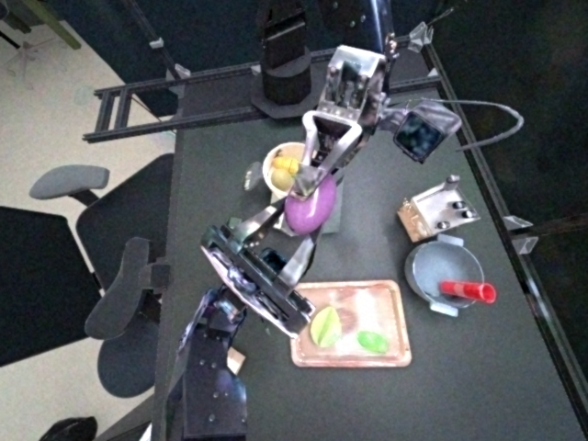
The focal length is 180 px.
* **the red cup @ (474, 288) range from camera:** 30 centimetres.
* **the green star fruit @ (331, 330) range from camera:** 34 centimetres.
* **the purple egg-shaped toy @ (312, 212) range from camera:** 17 centimetres.
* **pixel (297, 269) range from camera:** 17 centimetres.
